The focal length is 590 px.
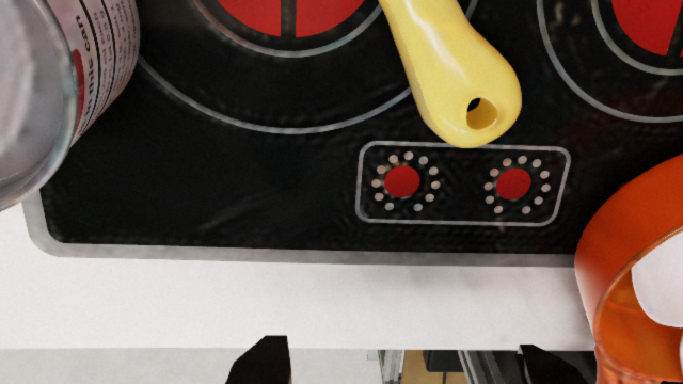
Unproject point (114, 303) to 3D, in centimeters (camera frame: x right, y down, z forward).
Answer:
(-8.2, 4.0, 21.1)

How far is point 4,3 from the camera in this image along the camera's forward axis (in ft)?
0.371

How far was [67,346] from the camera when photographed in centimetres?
21.9

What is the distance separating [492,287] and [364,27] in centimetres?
10.9

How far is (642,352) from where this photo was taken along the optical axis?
8.16 inches

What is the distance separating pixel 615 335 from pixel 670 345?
0.081 ft

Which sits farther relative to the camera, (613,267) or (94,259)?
(94,259)

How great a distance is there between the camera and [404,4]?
0.148 meters

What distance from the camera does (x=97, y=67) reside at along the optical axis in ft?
0.422

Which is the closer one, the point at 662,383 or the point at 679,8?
the point at 679,8

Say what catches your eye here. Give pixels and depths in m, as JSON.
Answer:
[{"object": "knife", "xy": [443, 58], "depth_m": 0.152}]

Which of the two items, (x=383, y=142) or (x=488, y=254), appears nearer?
(x=383, y=142)

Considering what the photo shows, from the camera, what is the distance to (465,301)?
0.219 metres

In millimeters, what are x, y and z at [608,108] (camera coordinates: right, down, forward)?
(82, -26, 180)

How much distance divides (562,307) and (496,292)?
2.8 cm

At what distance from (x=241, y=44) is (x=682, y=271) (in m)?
0.159

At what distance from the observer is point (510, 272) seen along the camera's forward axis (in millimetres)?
214

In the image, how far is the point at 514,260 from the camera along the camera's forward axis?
204 millimetres
